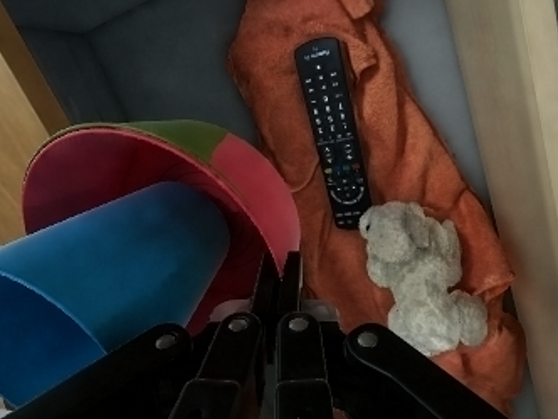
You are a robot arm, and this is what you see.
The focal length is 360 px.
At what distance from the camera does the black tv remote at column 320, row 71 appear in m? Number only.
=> 0.366
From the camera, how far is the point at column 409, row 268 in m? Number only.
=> 0.365
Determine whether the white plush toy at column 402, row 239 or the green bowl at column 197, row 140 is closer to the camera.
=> green bowl
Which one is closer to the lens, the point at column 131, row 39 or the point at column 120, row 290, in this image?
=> point at column 120, row 290
